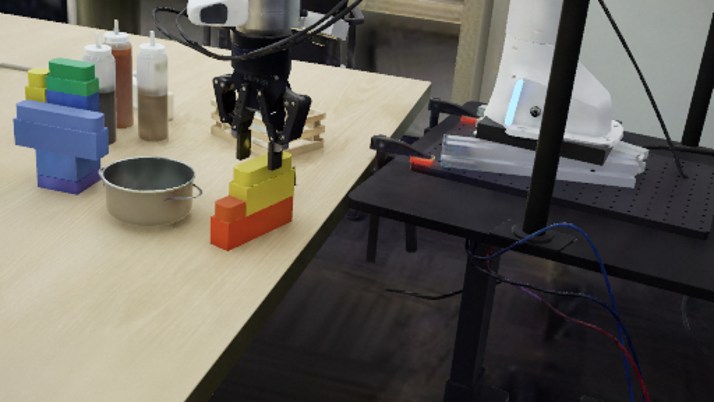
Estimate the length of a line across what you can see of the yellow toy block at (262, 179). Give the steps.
Physical size ≈ 6.6 cm
Edge pixels: (253, 159), (273, 204)
Size in pixels = sqrt((273 - 253)^2 + (204 - 159)^2) = 49 px
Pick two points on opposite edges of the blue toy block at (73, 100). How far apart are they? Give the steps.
Physical size ≈ 7.0 cm
Edge pixels: (46, 99), (98, 102)
Size in pixels = sqrt((98 - 46)^2 + (102 - 99)^2) = 52 px
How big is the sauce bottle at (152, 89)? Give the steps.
Physical size ≈ 14.0 cm
Edge pixels: (152, 56), (152, 142)
Size in pixels = 142 - 56 = 86 px
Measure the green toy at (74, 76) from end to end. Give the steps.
Physical size ≈ 6.6 cm
Edge pixels: (49, 72), (98, 81)
Size in pixels = sqrt((98 - 49)^2 + (81 - 72)^2) = 50 px
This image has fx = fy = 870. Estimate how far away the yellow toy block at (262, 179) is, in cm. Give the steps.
Depth = focal length * physical size / size in pixels = 870 * 6.6 / 49 = 117.2 cm
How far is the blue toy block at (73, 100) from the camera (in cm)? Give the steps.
Depth = focal length * physical size / size in pixels = 870 * 7.0 / 52 = 117.1 cm
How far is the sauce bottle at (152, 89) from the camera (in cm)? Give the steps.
Depth = focal length * physical size / size in pixels = 870 * 14.0 / 86 = 141.6 cm
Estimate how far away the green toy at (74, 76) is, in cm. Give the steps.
Depth = focal length * physical size / size in pixels = 870 * 6.6 / 50 = 114.8 cm
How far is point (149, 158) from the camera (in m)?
1.197
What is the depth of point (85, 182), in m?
1.210
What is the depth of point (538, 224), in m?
1.174
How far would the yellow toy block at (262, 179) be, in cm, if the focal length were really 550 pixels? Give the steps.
Depth = focal length * physical size / size in pixels = 550 * 6.6 / 49 = 74.1 cm
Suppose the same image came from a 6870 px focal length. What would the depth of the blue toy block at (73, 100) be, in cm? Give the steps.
Depth = focal length * physical size / size in pixels = 6870 * 7.0 / 52 = 924.8 cm
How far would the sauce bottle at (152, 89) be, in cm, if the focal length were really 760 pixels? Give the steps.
Depth = focal length * physical size / size in pixels = 760 * 14.0 / 86 = 123.7 cm
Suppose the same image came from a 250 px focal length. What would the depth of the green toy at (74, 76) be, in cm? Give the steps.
Depth = focal length * physical size / size in pixels = 250 * 6.6 / 50 = 33.0 cm
